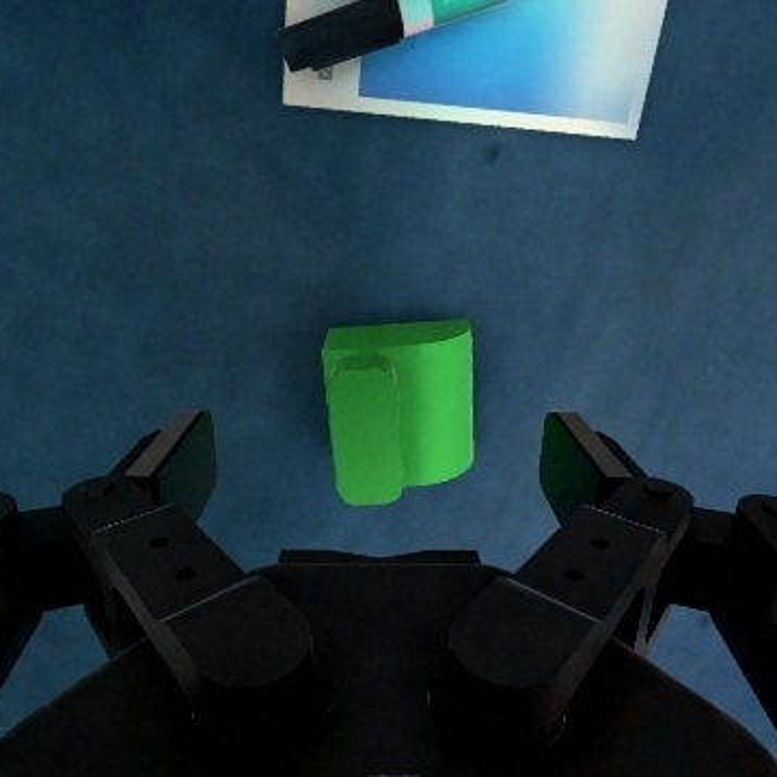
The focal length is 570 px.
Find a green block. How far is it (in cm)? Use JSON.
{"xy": [378, 443], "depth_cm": 22.0}
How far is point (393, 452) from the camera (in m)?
0.221
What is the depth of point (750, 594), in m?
0.099
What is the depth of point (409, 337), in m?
0.236
